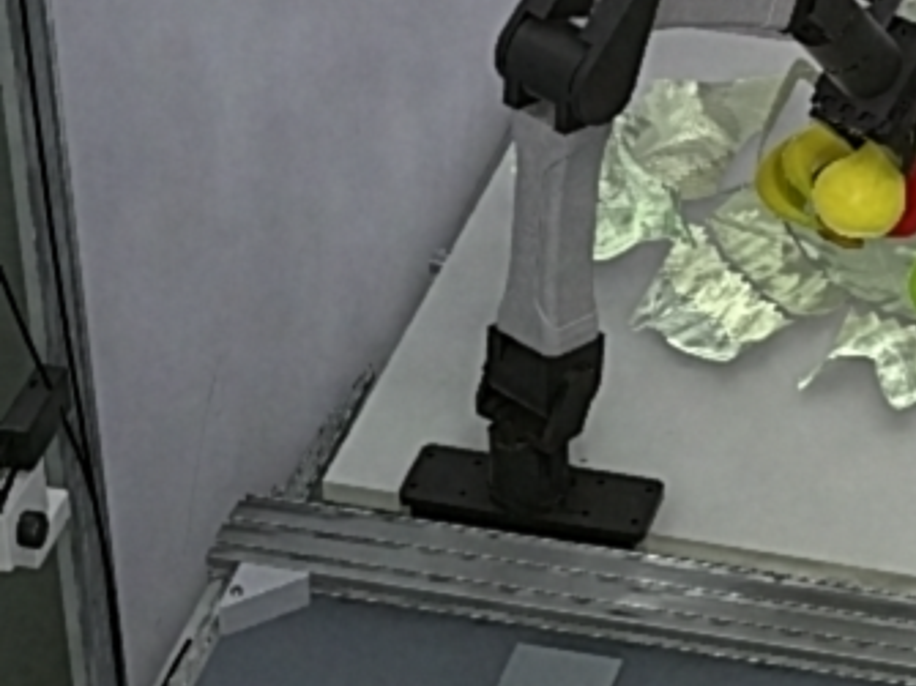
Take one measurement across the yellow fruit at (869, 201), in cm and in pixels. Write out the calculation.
Actual span ≈ 7.2 cm
Edges: (831, 163), (894, 226)
Apparent span = √((894 - 831)² + (226 - 163)²) = 89 px
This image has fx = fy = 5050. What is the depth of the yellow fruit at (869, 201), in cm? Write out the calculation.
Distance = focal length × actual span / apparent span = 5050 × 7.2 / 89 = 408.5 cm
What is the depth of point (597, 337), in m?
3.859
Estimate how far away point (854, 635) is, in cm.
379.0
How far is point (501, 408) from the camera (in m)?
3.900
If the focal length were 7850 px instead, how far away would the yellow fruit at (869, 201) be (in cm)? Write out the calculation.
Distance = focal length × actual span / apparent span = 7850 × 7.2 / 89 = 635.1 cm
